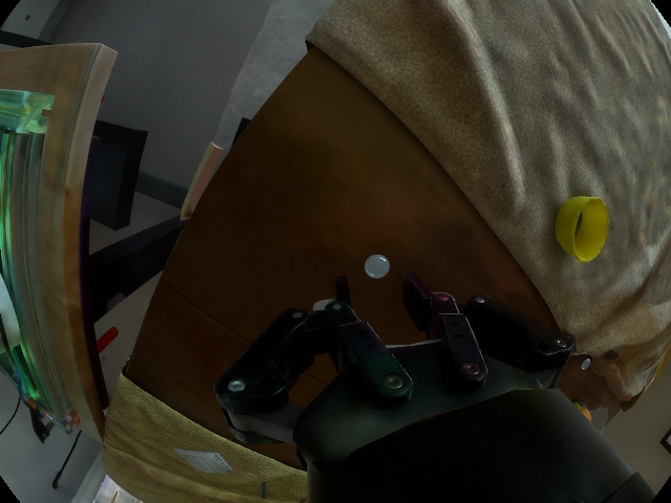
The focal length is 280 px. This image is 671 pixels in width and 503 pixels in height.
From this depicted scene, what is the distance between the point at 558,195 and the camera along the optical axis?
184 millimetres

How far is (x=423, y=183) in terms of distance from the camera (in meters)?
0.191

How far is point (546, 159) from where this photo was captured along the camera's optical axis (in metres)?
0.176

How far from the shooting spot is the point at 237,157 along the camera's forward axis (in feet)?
0.590

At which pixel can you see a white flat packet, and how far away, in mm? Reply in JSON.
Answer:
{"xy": [212, 460], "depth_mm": 278}

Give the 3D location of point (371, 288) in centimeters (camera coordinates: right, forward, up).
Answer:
(2.8, 21.4, -2.9)

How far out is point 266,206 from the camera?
192 mm

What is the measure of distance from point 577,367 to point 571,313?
0.142 m

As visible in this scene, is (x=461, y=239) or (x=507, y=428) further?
(x=461, y=239)

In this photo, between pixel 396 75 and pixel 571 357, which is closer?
pixel 396 75

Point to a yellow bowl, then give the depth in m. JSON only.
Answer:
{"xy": [585, 237], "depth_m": 0.191}

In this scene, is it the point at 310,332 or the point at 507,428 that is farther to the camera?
the point at 310,332

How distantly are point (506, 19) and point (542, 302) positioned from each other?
270 mm

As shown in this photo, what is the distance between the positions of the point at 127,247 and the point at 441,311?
445 millimetres

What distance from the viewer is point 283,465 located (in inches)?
11.24

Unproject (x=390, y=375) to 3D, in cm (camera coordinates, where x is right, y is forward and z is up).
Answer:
(1.6, 7.5, -3.6)

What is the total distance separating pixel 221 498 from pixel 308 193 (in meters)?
0.517

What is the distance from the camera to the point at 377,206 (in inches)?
7.67

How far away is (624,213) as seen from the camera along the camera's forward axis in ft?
0.628
